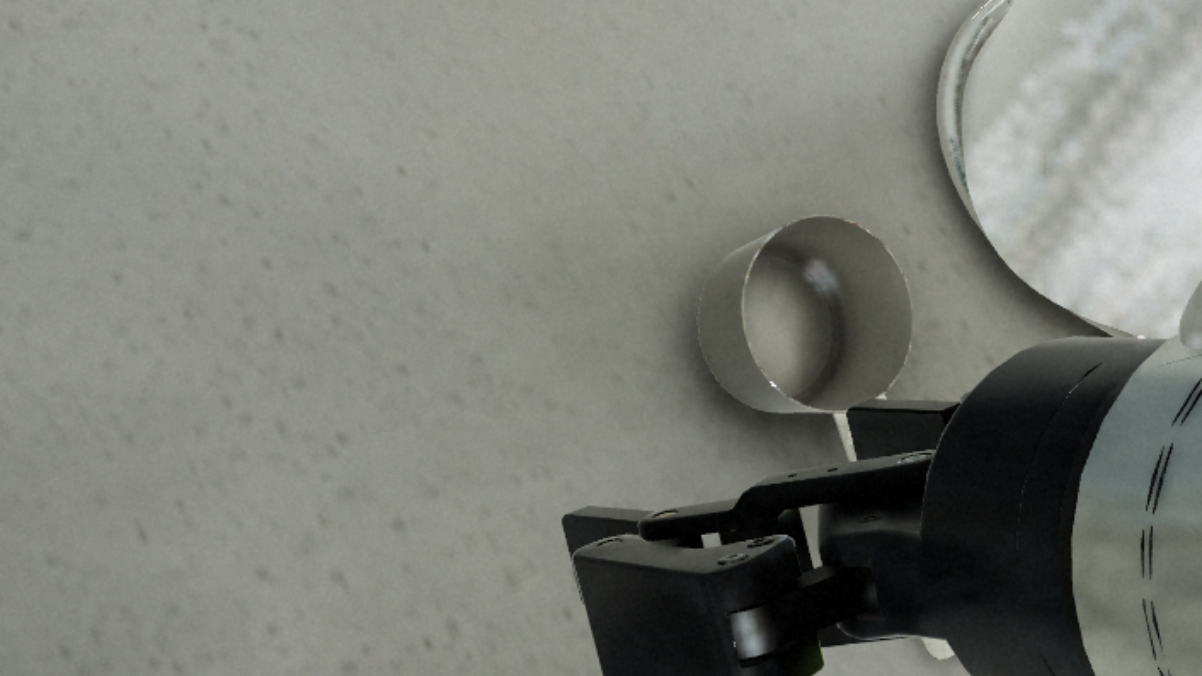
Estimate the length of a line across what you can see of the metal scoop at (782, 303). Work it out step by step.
Actual size ≈ 5.7 cm
Endpoints: (715, 267), (902, 368)
Size in pixels = √((902 - 715)² + (368 - 267)²) = 213 px
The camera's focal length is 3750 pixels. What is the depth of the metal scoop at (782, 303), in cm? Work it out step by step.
Depth = focal length × actual size / size in pixels = 3750 × 5.7 / 213 = 100.4 cm
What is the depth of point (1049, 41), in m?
1.039
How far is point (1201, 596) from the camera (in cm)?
62.6
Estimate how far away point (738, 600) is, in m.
0.705
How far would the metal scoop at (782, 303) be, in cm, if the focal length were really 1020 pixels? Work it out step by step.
Depth = focal length × actual size / size in pixels = 1020 × 5.7 / 213 = 27.3 cm
